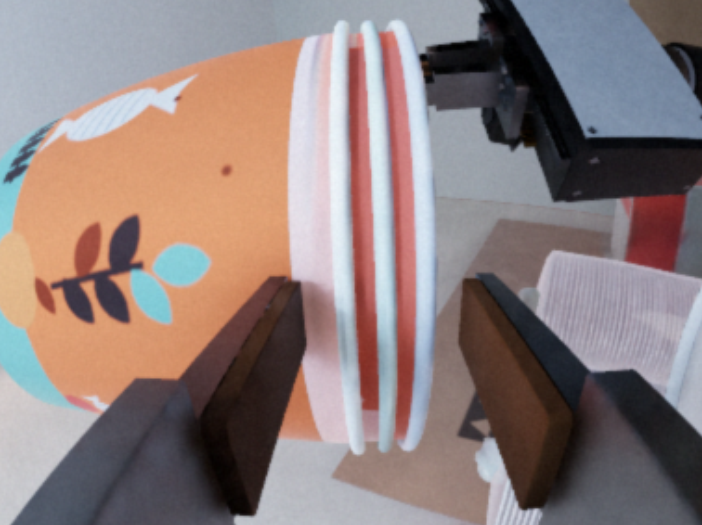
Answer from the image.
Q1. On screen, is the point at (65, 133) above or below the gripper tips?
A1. Above

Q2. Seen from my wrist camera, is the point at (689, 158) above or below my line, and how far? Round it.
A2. Up 4 cm

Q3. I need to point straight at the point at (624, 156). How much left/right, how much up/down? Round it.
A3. Right 10 cm, then up 4 cm

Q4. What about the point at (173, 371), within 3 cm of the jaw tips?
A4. No

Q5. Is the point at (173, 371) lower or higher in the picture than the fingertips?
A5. Lower

